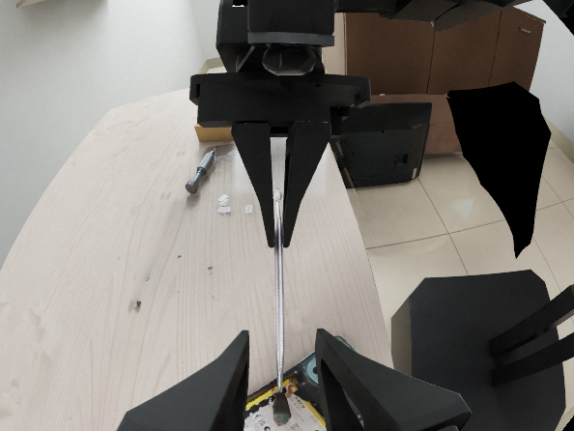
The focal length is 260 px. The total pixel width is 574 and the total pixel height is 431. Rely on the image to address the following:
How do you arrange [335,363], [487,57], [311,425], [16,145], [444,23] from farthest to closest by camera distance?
[487,57]
[16,145]
[444,23]
[311,425]
[335,363]

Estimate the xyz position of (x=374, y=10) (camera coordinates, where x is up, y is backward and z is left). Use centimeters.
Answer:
(21.4, -20.7, -9.9)

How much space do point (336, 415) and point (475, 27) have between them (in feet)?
5.326

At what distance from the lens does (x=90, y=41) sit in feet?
2.665

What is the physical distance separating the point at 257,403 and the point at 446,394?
0.582 feet

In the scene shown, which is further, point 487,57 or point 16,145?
point 487,57

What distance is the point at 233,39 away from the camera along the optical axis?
120 mm

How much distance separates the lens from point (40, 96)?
0.582 metres

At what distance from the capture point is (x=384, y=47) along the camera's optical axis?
989 mm

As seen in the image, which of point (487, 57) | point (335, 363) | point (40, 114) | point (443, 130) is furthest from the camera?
point (443, 130)

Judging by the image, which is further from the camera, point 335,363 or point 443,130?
point 443,130

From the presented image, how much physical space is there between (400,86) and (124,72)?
61.57 inches

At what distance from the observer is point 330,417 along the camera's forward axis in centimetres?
7.9

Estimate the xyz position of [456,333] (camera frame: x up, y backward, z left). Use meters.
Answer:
(-0.352, -0.603, -0.496)

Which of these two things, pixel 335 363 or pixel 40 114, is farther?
pixel 40 114

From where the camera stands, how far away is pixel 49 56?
1.910 ft

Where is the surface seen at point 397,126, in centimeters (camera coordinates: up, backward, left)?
(41.6, -112.9, -53.8)

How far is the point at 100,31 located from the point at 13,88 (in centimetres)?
69.5

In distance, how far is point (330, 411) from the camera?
82 mm

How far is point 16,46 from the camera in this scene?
403 millimetres

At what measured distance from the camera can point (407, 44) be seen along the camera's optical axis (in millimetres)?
973

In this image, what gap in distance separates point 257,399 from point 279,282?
0.112 meters

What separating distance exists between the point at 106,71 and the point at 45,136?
58.9 centimetres
